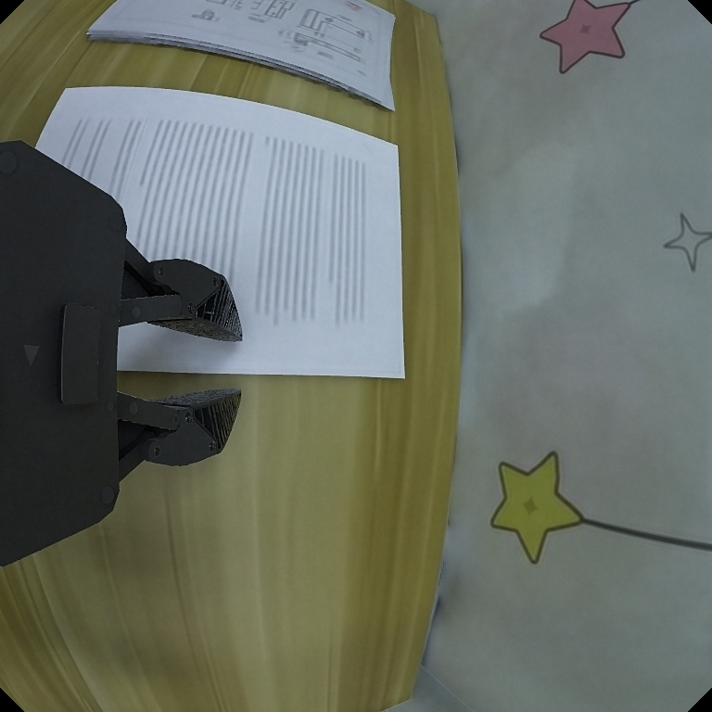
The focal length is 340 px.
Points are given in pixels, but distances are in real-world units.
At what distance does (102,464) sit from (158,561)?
173 millimetres

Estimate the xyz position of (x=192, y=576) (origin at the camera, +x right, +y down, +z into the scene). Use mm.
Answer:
(-114, 154, 179)

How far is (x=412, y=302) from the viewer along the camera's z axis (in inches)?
10.79

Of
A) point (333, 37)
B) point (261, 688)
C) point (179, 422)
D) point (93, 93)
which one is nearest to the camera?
point (179, 422)

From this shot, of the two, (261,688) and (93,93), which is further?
(261,688)

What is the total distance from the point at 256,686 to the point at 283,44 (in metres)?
0.586

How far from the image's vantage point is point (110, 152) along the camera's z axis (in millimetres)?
155

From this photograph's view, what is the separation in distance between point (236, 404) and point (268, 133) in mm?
200

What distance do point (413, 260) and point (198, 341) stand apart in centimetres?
18.4

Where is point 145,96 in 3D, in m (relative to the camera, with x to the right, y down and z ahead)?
(-0.158, -0.194, 0.162)

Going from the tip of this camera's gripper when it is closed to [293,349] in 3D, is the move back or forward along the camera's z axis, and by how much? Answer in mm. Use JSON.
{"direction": "forward", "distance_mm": 24}

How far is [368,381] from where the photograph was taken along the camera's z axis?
252 millimetres

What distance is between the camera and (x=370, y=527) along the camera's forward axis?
0.249 m

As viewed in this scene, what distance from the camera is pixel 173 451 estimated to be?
11.1 cm

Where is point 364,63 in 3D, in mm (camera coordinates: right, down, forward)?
(9, -298, 250)

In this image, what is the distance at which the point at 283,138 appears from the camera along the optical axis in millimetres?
217

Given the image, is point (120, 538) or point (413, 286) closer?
point (120, 538)

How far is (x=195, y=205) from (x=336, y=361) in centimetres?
14.6

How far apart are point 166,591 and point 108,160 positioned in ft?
0.984

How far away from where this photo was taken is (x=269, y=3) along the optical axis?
0.198 meters

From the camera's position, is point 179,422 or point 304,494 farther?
point 304,494

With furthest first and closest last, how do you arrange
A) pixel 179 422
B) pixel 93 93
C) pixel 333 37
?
pixel 333 37
pixel 93 93
pixel 179 422

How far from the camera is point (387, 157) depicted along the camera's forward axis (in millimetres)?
264

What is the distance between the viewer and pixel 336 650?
0.229 m

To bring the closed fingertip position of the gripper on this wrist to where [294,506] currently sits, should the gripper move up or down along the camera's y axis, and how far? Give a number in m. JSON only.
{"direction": "down", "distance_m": 0.101}

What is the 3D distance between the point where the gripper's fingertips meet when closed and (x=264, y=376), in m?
0.024

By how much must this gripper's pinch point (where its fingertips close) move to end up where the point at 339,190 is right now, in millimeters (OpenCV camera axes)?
(61, -135, 43)
